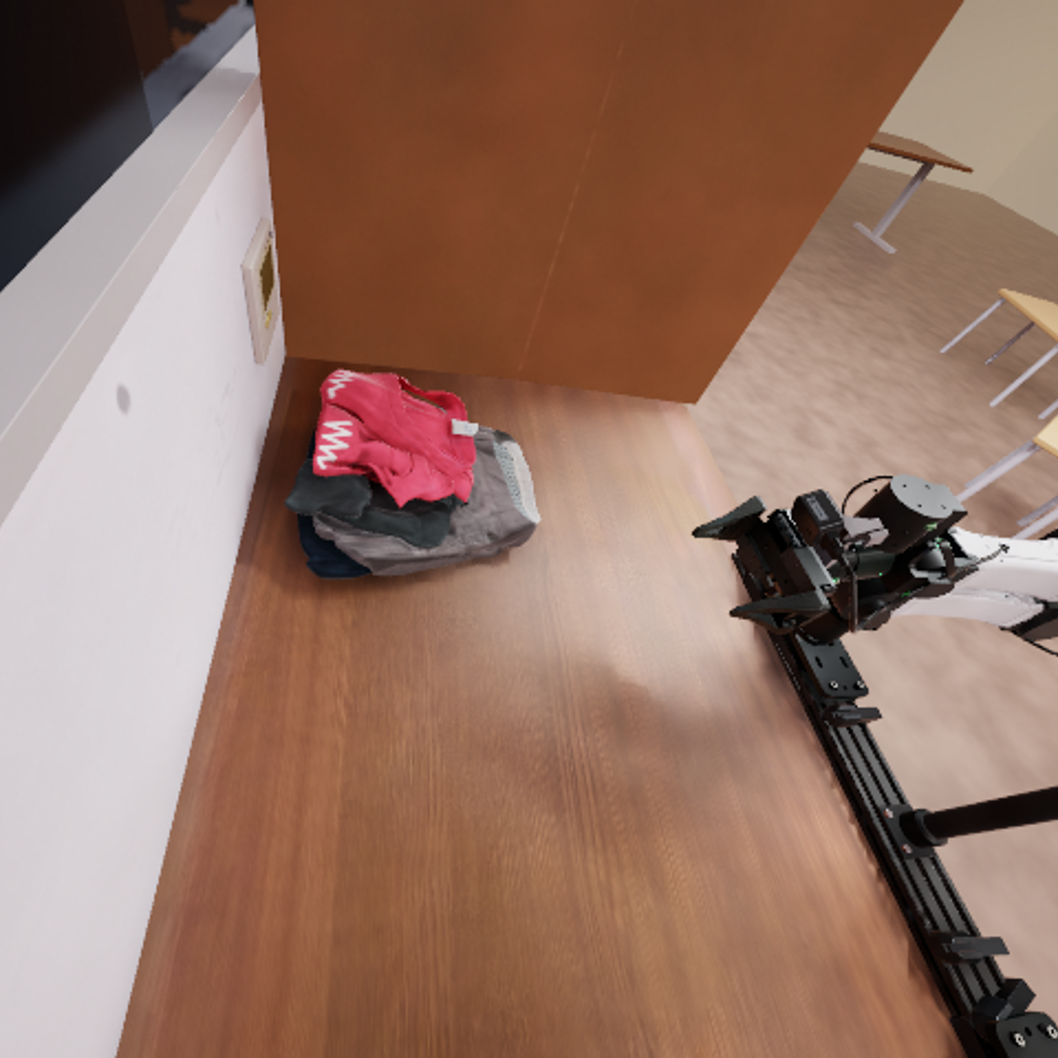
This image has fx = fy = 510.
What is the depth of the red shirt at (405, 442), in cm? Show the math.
True span ≈ 20.9 cm
Edge pixels: (315, 433), (473, 449)
Apparent span = √((473 - 315)² + (449 - 433)²) = 159 px
Distance from the camera = focal length × true span / apparent span = 510 × 20.9 / 159 = 67.0 cm
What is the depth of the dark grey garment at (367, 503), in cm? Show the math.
True span ≈ 19.7 cm
Edge pixels: (293, 485), (449, 524)
Apparent span = √((449 - 293)² + (524 - 485)²) = 161 px
Distance from the camera = focal length × true span / apparent span = 510 × 19.7 / 161 = 62.4 cm
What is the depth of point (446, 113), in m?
0.663
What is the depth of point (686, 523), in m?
0.853
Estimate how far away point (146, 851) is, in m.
0.407
